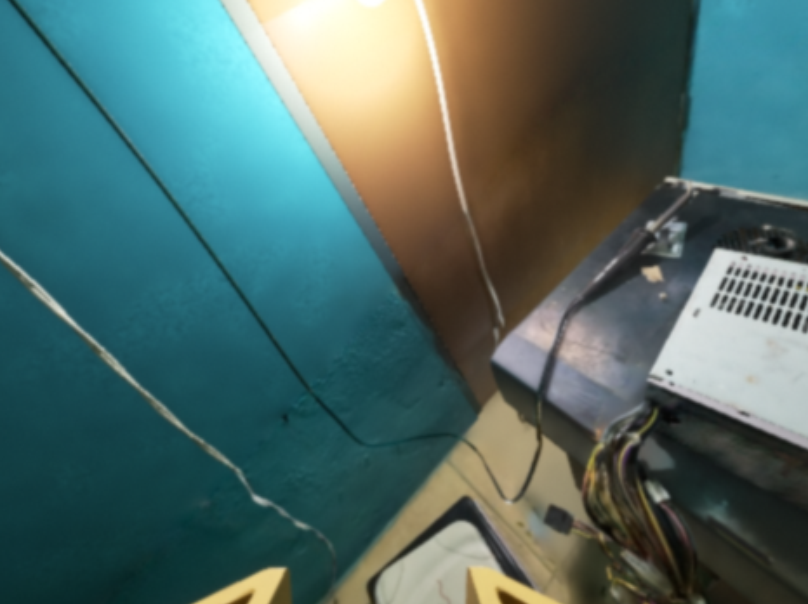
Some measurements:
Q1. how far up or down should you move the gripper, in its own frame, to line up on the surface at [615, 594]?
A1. Down: 0.226 m

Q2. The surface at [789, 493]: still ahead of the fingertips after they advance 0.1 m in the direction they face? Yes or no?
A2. Yes

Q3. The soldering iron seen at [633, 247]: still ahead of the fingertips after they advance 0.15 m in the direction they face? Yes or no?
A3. Yes

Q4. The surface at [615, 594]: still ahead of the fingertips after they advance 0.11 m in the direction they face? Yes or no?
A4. Yes

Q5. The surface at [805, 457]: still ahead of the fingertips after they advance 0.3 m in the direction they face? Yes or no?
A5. No

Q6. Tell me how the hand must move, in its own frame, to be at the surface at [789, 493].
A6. Right: 0.271 m, down: 0.114 m, forward: 0.153 m

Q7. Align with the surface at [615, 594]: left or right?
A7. Right

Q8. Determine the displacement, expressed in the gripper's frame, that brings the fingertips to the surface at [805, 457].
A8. Right: 0.243 m, down: 0.066 m, forward: 0.127 m

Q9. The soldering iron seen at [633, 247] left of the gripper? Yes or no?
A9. No

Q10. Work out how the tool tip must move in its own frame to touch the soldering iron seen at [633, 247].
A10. Right: 0.272 m, up: 0.032 m, forward: 0.354 m

